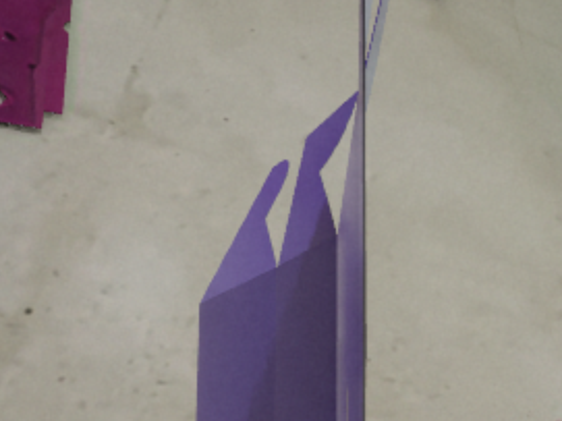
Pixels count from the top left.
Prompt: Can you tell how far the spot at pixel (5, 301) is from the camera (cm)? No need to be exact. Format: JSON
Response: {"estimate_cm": 72}

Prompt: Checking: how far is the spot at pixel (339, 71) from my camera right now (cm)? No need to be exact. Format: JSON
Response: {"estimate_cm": 118}

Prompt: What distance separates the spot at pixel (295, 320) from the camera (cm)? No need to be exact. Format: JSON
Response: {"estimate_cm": 34}

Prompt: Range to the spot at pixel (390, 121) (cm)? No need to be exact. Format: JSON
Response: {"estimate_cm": 113}

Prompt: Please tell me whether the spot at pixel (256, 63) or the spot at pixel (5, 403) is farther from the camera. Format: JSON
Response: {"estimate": "spot at pixel (256, 63)"}

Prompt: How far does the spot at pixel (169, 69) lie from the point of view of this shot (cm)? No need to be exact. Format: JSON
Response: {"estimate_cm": 105}

